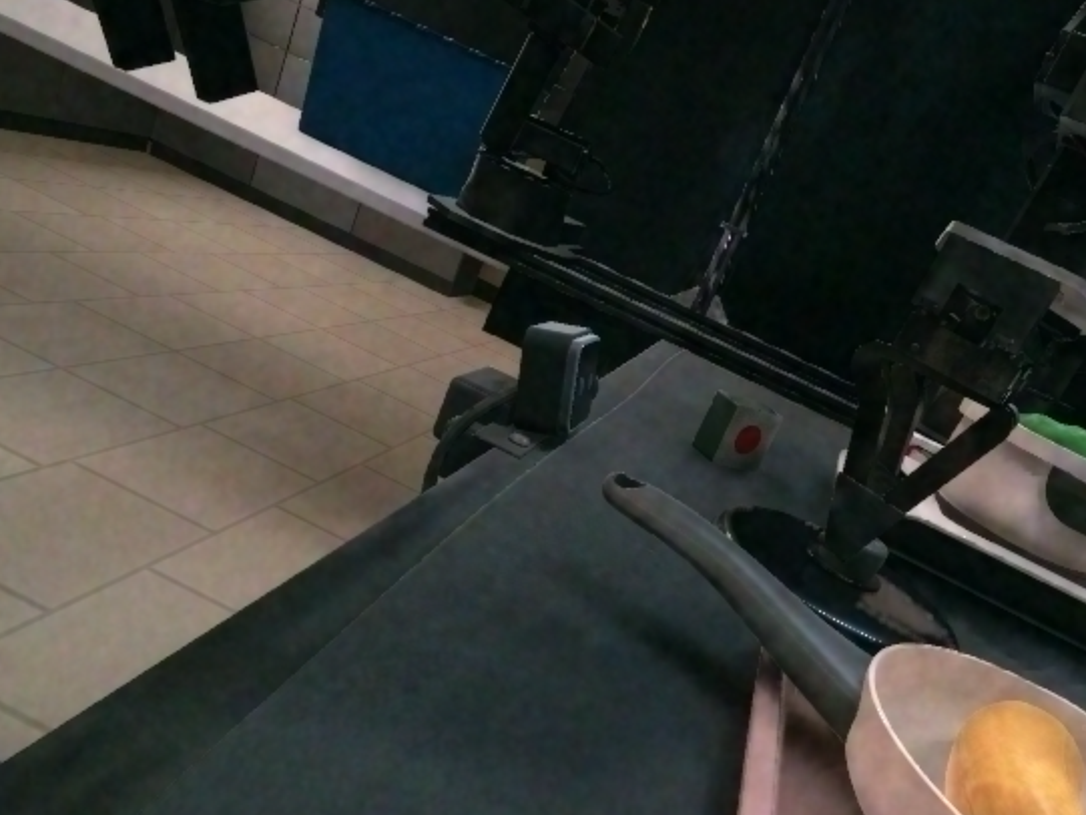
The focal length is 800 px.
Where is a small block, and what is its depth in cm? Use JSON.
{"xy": [725, 436], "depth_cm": 44.5}
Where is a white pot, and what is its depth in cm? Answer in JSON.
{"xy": [1050, 488], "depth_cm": 40.3}
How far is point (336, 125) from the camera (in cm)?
136.2
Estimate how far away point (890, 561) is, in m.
0.43
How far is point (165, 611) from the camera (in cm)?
125.9
